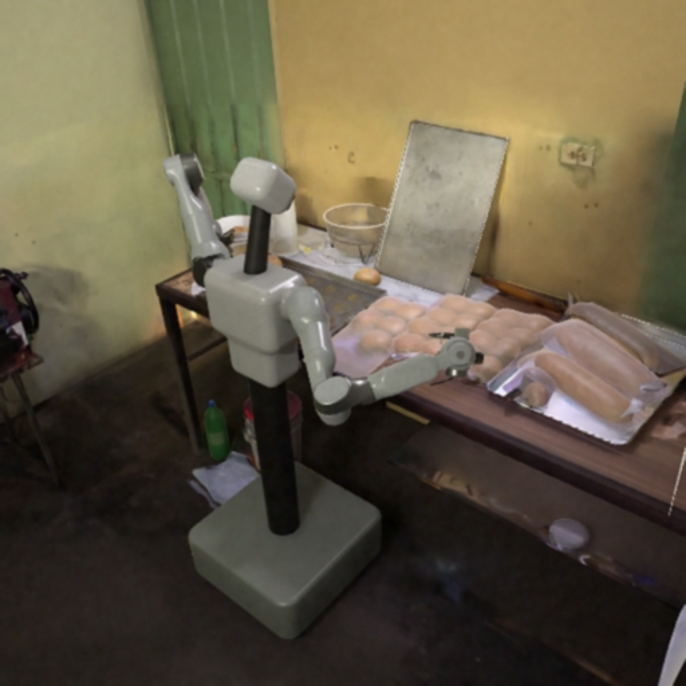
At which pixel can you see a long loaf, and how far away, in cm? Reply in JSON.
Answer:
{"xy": [592, 406], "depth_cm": 206.1}

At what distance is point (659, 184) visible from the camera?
2290mm

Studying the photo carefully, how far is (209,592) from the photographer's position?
9.072 ft

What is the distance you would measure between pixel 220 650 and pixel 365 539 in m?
0.675

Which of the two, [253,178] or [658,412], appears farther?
[658,412]

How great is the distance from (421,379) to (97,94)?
8.937 feet

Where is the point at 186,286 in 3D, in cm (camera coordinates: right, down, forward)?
(-67.3, -24.5, 293.9)

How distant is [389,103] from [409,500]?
1.757 meters

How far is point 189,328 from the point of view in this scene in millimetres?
4527

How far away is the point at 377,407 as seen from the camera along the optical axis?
3718 mm

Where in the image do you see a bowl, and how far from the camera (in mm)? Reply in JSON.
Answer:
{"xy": [359, 219], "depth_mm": 3196}

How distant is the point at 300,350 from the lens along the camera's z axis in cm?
247.7

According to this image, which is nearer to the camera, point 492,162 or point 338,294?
point 492,162

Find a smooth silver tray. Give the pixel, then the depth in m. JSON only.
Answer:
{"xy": [566, 414], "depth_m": 2.103}

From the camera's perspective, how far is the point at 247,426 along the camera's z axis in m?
3.249

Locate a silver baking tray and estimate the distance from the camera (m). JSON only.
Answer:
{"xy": [428, 256], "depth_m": 2.806}

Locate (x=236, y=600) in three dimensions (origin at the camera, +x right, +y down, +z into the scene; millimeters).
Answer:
(-410, 993, 2625)

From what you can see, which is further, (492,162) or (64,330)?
(64,330)

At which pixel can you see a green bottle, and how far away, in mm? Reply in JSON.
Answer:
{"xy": [216, 445], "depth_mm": 3360}

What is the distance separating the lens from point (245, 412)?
10.559 ft

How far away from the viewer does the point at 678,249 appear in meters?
2.344

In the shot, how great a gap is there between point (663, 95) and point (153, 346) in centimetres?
323.4
